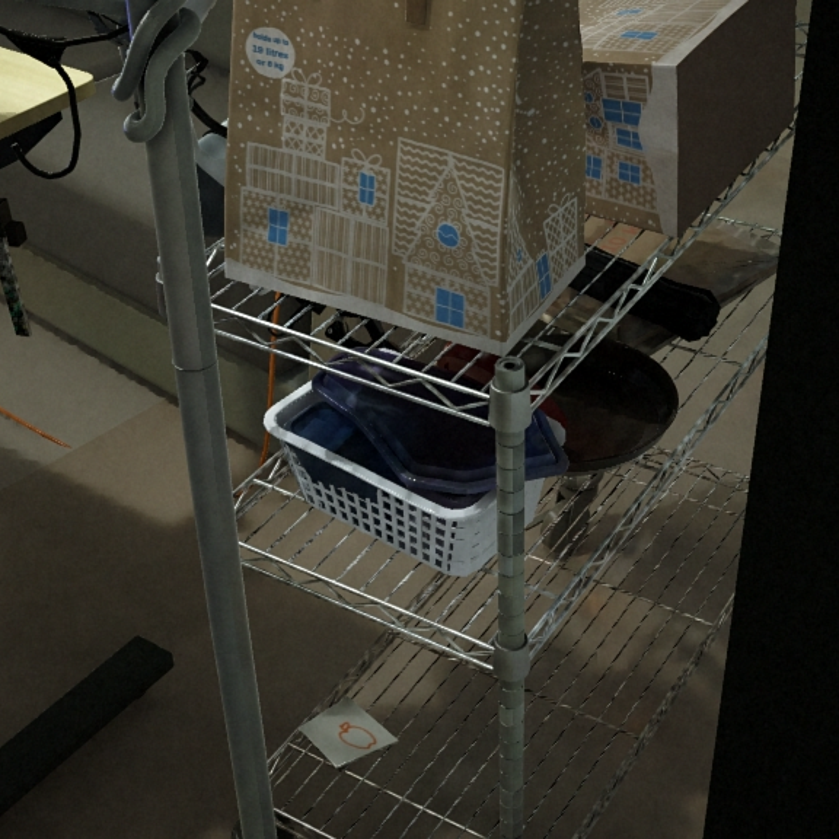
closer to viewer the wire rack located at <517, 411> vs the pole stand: the pole stand
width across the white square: 9 cm
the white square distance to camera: 195 cm
